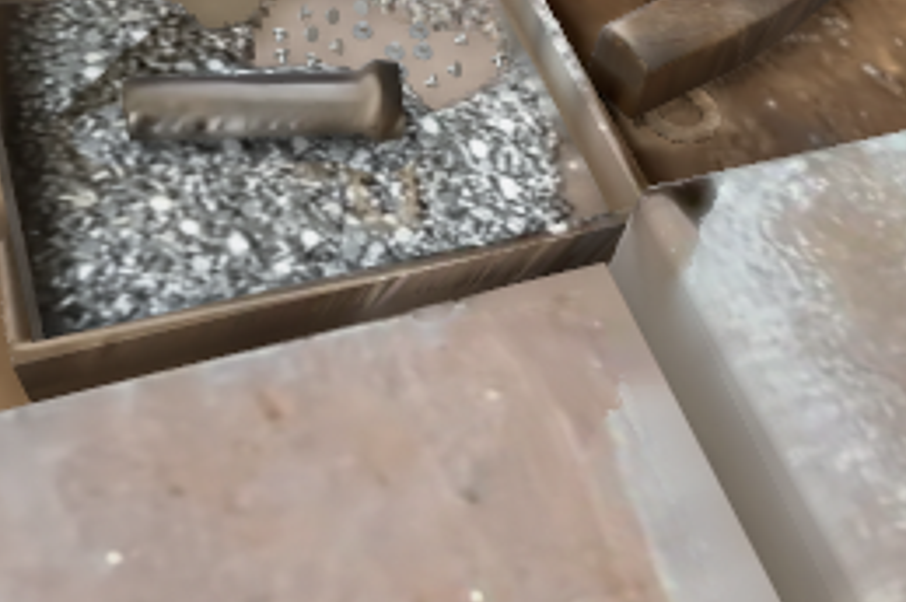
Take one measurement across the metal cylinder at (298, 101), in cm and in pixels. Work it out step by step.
Real span ≈ 8.0 cm
Edge pixels: (123, 101), (402, 101)
Span in pixels = 402 - 123 = 279 px
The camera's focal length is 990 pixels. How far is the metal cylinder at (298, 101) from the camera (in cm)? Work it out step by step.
Distance = focal length × real span / span in pixels = 990 × 8.0 / 279 = 28.4 cm
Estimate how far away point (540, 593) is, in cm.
24.3
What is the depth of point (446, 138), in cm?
32.5
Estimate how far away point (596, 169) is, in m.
0.327
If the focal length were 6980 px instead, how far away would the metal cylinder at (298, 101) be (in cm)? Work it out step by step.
Distance = focal length × real span / span in pixels = 6980 × 8.0 / 279 = 200.1 cm
